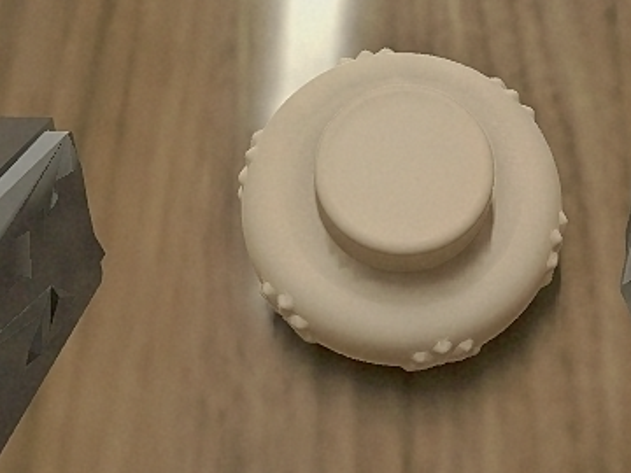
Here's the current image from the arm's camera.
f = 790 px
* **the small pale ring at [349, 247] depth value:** 11.5 cm
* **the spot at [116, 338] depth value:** 13.6 cm
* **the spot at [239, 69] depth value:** 14.8 cm
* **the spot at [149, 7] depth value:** 15.3 cm
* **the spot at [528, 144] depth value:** 12.2 cm
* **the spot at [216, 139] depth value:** 14.5 cm
